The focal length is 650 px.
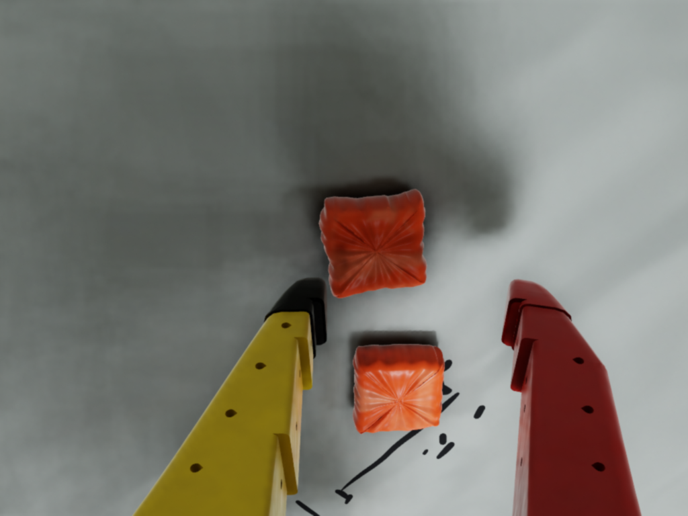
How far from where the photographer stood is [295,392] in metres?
0.105

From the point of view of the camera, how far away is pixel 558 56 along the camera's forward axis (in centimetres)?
12.3

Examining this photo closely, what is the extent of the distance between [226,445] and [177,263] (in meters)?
0.056

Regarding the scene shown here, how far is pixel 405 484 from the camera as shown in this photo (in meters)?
0.174

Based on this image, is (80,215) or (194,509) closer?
(194,509)

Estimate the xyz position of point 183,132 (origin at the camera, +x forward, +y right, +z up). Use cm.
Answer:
(12.5, -3.1, 2.4)

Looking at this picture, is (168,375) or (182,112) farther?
(168,375)

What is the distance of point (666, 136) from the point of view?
0.434 ft

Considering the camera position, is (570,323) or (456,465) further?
(456,465)

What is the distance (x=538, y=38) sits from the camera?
12.1 centimetres

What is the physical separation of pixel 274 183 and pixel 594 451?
0.250 feet

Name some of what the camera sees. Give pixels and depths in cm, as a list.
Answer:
- orange candy (390, 246): 12.9 cm

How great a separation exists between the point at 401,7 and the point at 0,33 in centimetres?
7.1

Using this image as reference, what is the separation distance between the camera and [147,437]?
0.525 ft

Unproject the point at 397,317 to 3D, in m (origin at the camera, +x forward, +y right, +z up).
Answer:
(0.148, 0.012, -0.014)

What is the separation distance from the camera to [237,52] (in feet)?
0.389

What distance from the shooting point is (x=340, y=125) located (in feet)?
0.415

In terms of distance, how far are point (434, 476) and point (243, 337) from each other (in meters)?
0.067
